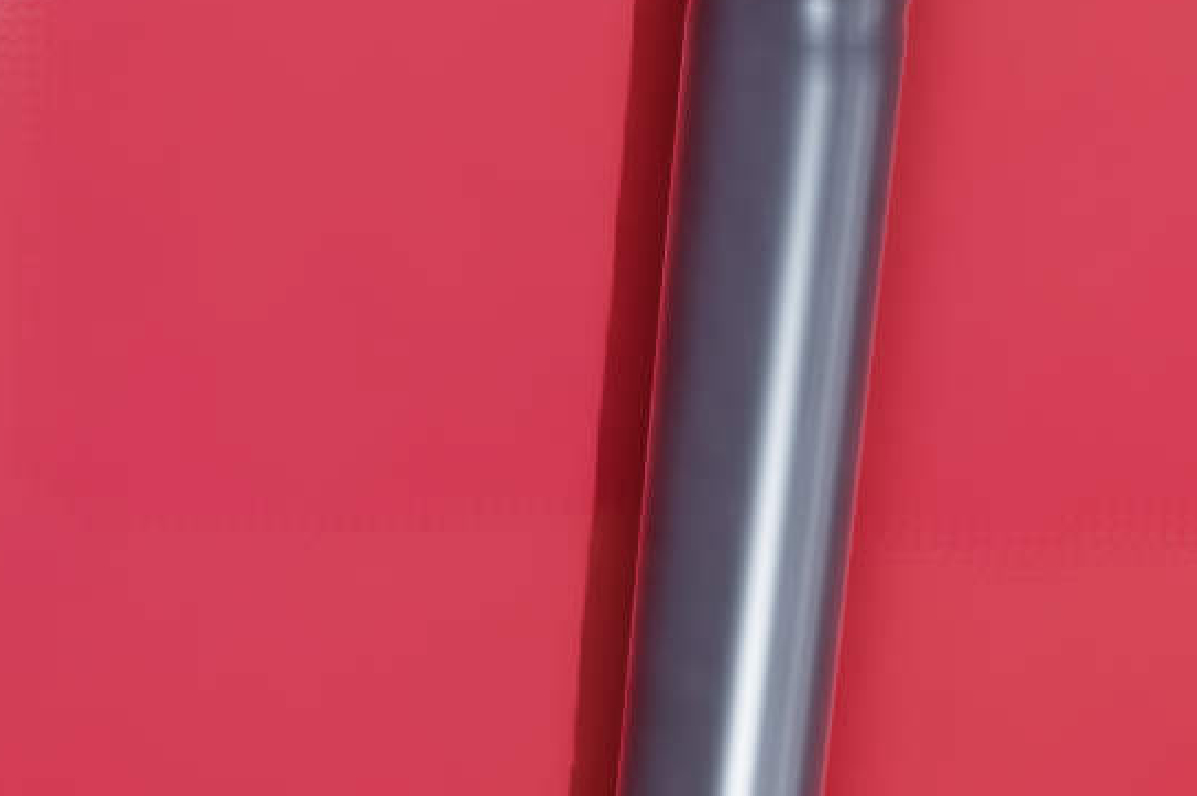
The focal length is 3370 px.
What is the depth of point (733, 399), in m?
0.170
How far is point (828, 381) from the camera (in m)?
0.171
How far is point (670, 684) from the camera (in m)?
0.176
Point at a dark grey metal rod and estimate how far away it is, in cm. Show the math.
Position in the image: (718, 515)
Edge pixels: (653, 378), (866, 401)
Size in the image = √((866 − 653)² + (401 − 378)²) = 214 px
Actual size ≈ 1.1 cm
Distance = focal length × actual size ÷ size in the image = 3370 × 1.1 ÷ 214 = 17.3 cm
